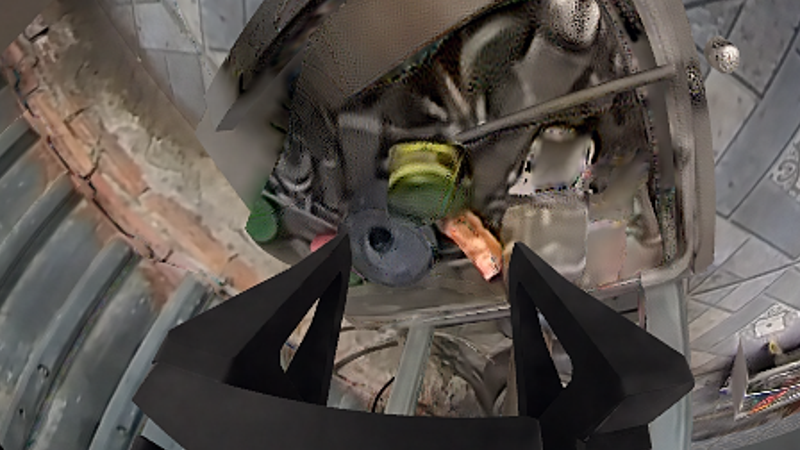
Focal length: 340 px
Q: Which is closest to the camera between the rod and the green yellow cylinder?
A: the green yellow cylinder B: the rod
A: B
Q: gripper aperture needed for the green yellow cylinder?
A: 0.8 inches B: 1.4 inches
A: B
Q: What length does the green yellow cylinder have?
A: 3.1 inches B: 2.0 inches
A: B
